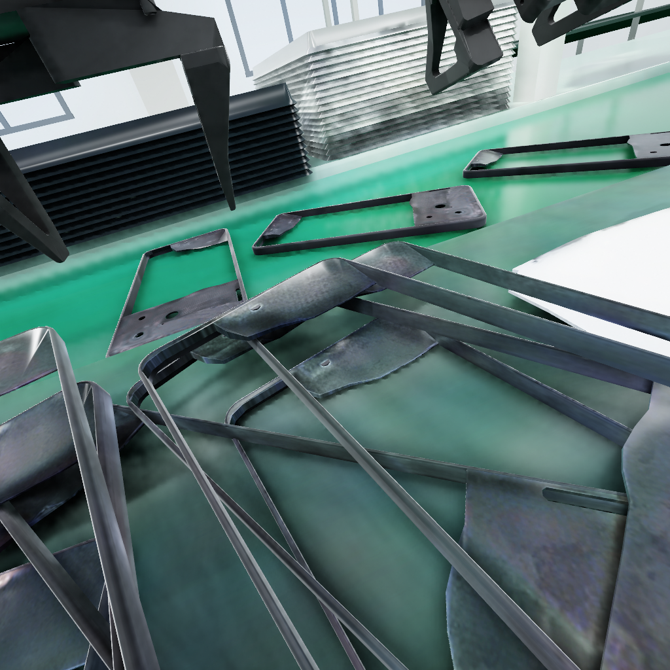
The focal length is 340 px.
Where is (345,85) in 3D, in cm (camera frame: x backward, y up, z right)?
(-40.2, 29.6, 1.2)

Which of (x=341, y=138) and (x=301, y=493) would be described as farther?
(x=341, y=138)

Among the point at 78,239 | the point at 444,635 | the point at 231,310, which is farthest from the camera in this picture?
the point at 78,239

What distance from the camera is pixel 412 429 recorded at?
0.099 m

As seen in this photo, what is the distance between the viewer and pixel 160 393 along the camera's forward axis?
134 mm

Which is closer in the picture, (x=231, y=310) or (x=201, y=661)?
(x=201, y=661)

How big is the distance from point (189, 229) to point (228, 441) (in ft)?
1.036

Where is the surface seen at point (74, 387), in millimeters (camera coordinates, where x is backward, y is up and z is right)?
(-86, -13, -66)

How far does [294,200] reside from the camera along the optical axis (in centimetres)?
37.1

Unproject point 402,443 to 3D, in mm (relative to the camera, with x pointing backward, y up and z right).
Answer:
(-96, -31, 19)

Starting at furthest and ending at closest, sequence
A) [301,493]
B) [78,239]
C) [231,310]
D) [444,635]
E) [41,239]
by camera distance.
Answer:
[78,239]
[41,239]
[231,310]
[301,493]
[444,635]

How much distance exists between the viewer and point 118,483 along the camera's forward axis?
71 mm

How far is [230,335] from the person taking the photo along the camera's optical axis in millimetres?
103

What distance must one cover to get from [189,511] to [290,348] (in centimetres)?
6.8

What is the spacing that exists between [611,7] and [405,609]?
359mm

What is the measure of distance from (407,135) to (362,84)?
3.48 inches

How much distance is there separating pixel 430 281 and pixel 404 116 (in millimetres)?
388

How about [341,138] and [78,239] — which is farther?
[341,138]

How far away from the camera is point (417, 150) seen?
44.9cm

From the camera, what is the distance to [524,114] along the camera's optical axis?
0.480 meters

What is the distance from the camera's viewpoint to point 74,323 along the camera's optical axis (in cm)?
23.3

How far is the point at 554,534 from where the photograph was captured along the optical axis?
6.1 cm

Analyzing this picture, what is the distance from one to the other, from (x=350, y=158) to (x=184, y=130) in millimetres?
195
